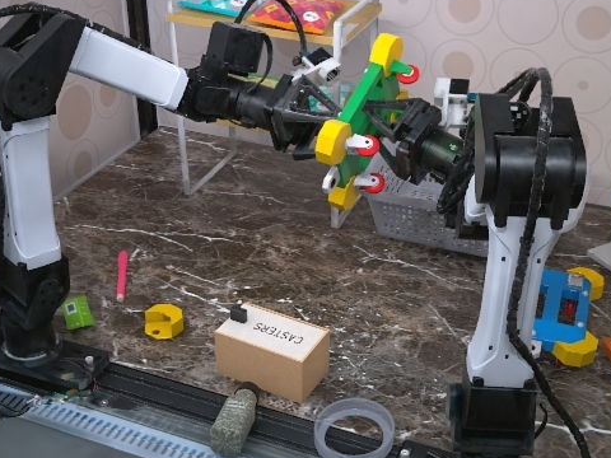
Please verify whether the lens is less than 50cm from the spot at pixel (344, 379). Answer yes or no. -> No.
Between the green dolly @ (386, 83) and the spot at pixel (168, 135), what's closest to the camera? -> The green dolly @ (386, 83).
is the blue dolly @ (584, 288) behind the green jar @ (236, 412) depth-wise
Answer yes or no. -> Yes.
Given the box @ (276, 368) and the spot at pixel (159, 261), return the one closer to the camera. -> The box @ (276, 368).
What is the distance between the camera and the spot at pixel (573, 197) in centimeters? No need to be exact. -> Around 77cm.
quick q: the spot at pixel (382, 379) under 220cm from the cam? Answer yes or no. -> Yes.
Which one is more in the foreground, the spot at pixel (322, 164) or the spot at pixel (587, 368)? -> The spot at pixel (587, 368).
how far away is the green jar @ (236, 412) from the box @ (276, 368)
Measure in centimeters. No need to be exact. -> Around 9cm.
